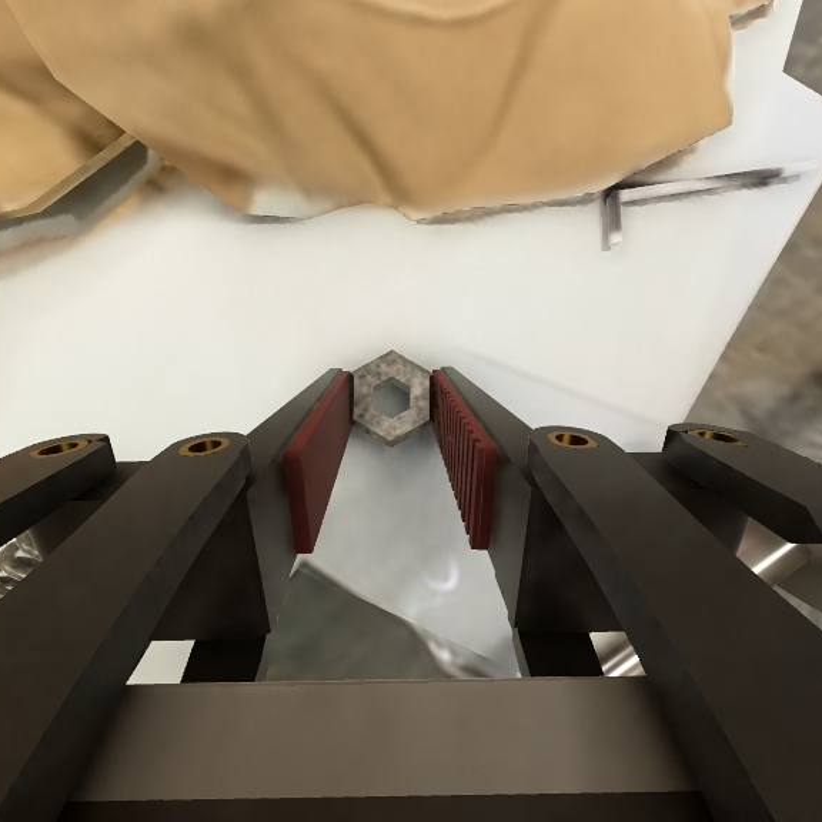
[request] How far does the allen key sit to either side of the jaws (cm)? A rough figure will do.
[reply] Right: 9 cm.
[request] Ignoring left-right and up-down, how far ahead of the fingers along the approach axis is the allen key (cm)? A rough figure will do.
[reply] 3 cm.
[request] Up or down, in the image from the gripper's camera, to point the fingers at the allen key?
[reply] Up.
